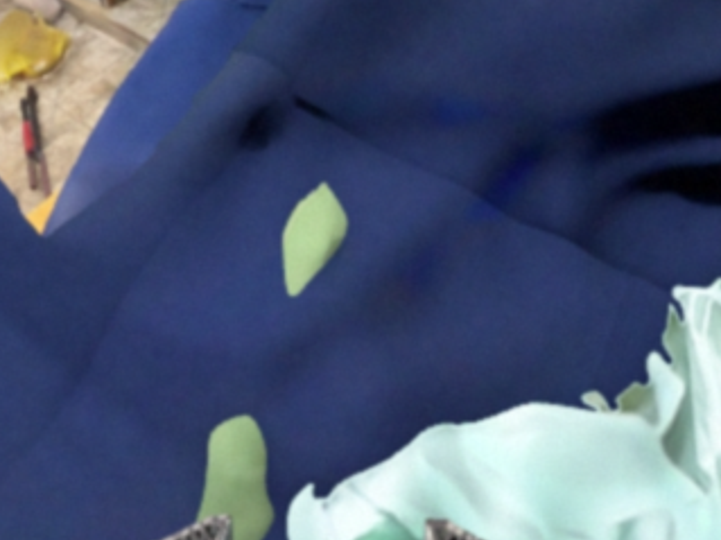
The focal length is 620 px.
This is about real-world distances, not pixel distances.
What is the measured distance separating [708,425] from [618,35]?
15.1cm

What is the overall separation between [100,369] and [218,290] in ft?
0.177

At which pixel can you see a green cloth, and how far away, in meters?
(252, 523), 0.192 meters

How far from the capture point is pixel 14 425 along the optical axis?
0.206m

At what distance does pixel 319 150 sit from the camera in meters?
0.260

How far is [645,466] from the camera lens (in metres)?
0.194

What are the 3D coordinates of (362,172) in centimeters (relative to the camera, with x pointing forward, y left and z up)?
(25.9, -0.1, 4.1)

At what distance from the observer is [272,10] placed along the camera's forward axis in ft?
0.820

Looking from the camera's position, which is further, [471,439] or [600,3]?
[600,3]

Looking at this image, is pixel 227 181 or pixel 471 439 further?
pixel 227 181

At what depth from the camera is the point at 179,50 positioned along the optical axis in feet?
1.221

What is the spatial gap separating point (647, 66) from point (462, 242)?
102mm

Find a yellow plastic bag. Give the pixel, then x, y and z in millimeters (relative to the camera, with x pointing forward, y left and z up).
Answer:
(19,48), at (1636, 1082, 645)

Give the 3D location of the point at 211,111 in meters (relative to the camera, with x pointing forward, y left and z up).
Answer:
(0.234, 0.060, 0.062)

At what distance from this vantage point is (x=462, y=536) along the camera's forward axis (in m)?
0.127

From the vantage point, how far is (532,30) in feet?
0.740

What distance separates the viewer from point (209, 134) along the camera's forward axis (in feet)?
0.762

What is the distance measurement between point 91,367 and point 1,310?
49 mm
